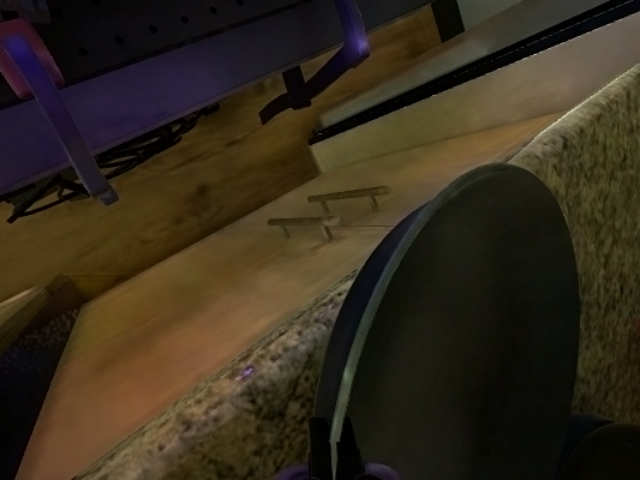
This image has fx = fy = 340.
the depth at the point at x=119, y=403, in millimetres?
290 millimetres
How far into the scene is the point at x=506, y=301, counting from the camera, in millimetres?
296 millimetres
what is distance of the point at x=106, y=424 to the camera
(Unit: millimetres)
268 millimetres
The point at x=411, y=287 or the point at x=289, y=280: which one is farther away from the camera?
the point at x=289, y=280
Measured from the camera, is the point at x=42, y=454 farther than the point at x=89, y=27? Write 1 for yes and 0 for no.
1
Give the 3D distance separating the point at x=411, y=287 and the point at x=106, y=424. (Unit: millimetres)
267 millimetres
